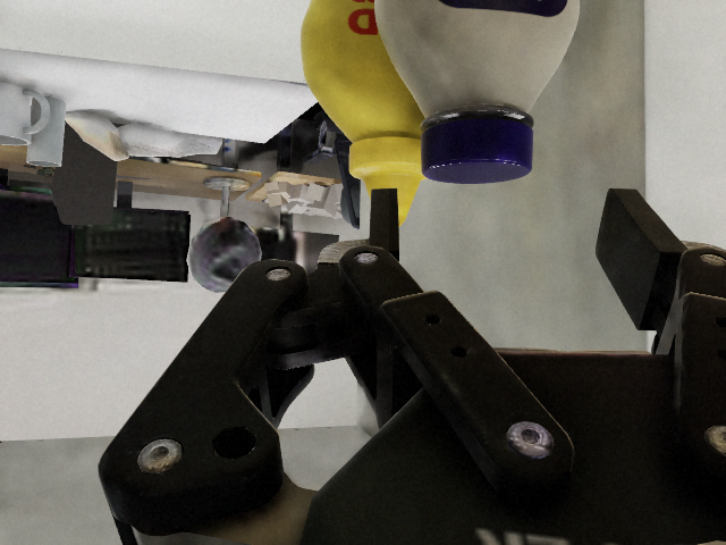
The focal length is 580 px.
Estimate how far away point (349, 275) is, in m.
0.116
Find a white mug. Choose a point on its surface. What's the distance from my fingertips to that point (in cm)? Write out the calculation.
Where the fingertips would meet: at (495, 213), depth ≈ 16.9 cm
White mug: at (9, 107), depth ≈ 79.7 cm
Ahead = object depth − fingertip depth = 79.7 − 16.9 = 62.8 cm
Right of the fingertips ≈ -52.8 cm
Down from the fingertips ≈ -21.1 cm
Total distance = √(ahead² + right² + down²) = √(62.8² + (-52.8)² + (-21.1)²) = 84.7 cm
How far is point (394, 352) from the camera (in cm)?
10.0
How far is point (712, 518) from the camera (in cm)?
7.0
